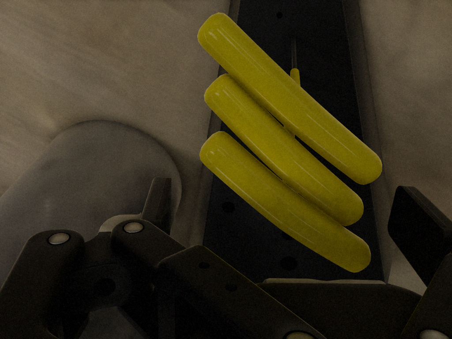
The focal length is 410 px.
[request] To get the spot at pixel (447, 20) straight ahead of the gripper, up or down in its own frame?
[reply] Up.
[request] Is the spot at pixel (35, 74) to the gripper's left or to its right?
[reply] Left.
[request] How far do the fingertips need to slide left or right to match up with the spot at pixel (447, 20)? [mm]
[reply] 98 mm to the right.
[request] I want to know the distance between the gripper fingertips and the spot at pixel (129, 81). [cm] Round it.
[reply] 13 cm.
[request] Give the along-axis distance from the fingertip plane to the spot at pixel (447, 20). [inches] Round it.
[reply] 3 in.
